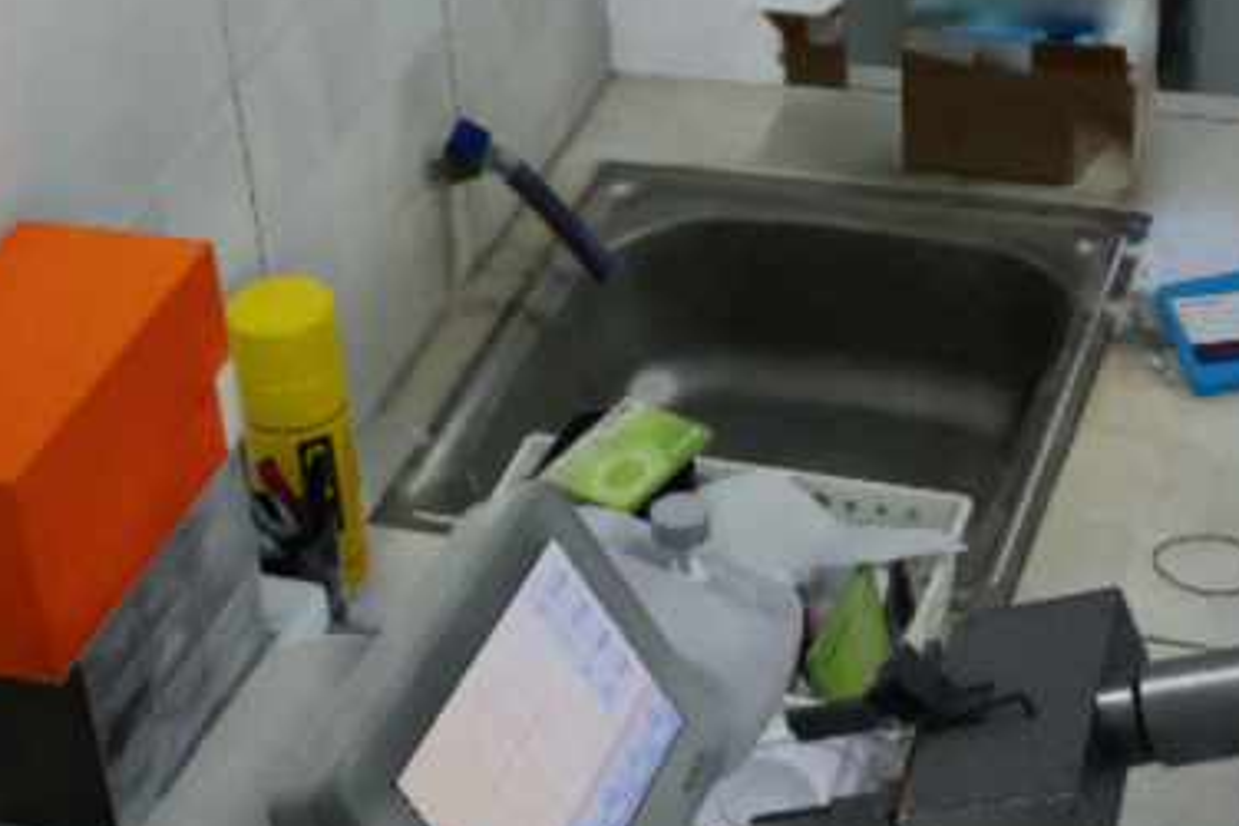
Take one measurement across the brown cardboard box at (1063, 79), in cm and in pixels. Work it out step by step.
Actual size ~ 18.3 cm
Endpoints: (902, 71), (1156, 85)
Size in the image = sqrt((1156 - 902)**2 + (85 - 71)**2) = 254 px
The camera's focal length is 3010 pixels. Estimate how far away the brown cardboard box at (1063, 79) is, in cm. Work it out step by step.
Distance from the camera = focal length * actual size / size in the image = 3010 * 18.3 / 254 = 216.9 cm
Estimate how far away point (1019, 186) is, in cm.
215.7
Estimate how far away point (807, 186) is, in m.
2.193
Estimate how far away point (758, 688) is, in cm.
138.2
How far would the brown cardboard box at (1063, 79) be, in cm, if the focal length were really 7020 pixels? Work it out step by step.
Distance from the camera = focal length * actual size / size in the image = 7020 * 18.3 / 254 = 505.8 cm
